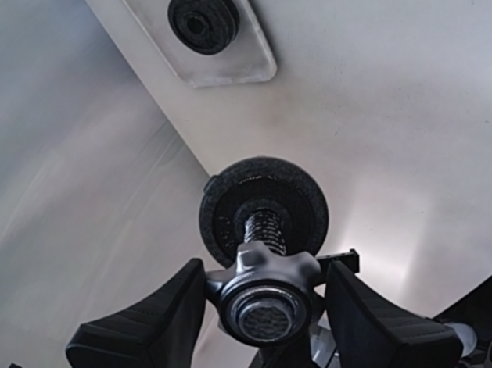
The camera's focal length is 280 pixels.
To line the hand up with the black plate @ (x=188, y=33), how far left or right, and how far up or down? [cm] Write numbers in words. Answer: Nine centimetres to the left and seventeen centimetres up.
